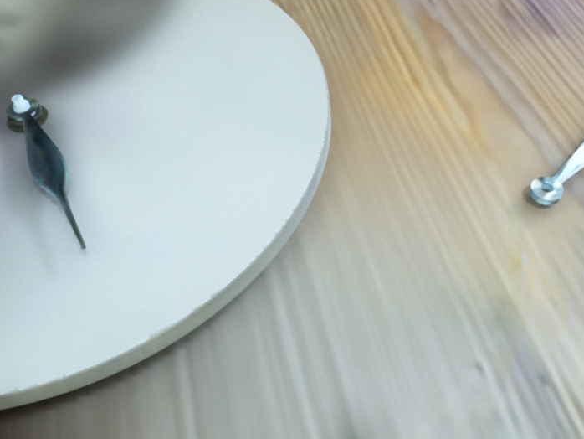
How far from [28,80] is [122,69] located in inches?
1.32

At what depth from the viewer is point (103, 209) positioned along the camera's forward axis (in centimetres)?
18.8

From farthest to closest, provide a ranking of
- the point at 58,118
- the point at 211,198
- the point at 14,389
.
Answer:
1. the point at 58,118
2. the point at 211,198
3. the point at 14,389

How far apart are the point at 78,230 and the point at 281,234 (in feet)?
0.185

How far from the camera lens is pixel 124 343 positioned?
0.522 ft

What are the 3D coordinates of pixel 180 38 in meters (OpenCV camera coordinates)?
(-0.042, -0.068, 0.240)

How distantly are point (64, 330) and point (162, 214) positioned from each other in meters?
0.043

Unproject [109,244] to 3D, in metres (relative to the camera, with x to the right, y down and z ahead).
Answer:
(-0.052, 0.007, 0.180)

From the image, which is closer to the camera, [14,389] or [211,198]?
[14,389]

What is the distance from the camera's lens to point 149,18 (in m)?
0.249

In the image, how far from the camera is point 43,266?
0.177 m

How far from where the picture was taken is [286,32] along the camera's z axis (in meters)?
0.237

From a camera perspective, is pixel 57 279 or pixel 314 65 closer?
pixel 57 279

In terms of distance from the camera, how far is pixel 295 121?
0.206m

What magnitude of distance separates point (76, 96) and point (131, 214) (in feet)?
0.202

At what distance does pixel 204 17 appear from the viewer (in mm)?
247

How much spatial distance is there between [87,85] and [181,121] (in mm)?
42

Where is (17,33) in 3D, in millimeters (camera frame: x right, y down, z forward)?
(-106, -72, 251)

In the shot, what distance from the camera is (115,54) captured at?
0.777 ft

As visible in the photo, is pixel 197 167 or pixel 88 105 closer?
pixel 197 167

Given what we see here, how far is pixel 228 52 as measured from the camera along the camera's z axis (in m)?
0.232

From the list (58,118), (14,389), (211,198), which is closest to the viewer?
(14,389)

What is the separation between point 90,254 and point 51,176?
0.030 metres
